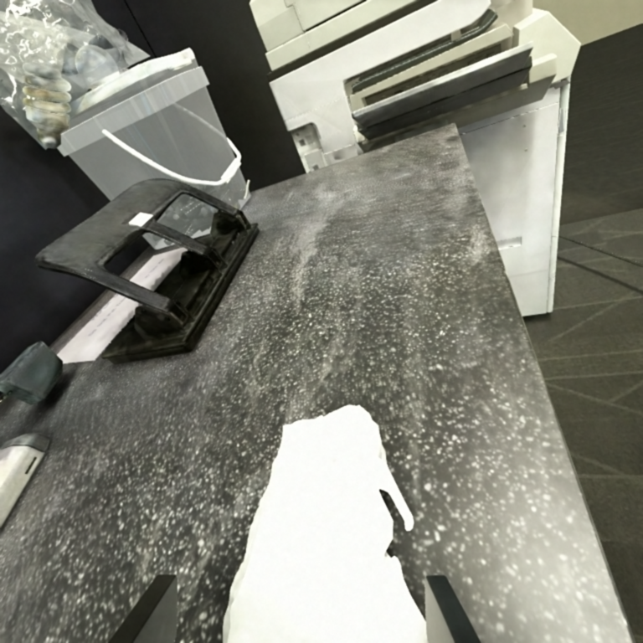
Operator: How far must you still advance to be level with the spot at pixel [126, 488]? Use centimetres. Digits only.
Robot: 13.2
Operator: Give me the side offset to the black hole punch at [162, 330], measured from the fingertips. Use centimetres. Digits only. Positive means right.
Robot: -16.5
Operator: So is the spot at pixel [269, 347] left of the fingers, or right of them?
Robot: left
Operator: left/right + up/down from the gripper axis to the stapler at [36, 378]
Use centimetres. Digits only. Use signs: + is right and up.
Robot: [-30.5, 4.9]
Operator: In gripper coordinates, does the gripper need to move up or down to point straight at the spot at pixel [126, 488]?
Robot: down
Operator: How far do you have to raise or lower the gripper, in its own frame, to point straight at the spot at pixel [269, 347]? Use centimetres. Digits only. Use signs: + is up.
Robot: 8.3
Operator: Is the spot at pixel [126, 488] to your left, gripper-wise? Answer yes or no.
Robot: Yes.
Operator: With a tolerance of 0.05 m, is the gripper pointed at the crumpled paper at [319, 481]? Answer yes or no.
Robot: Yes.
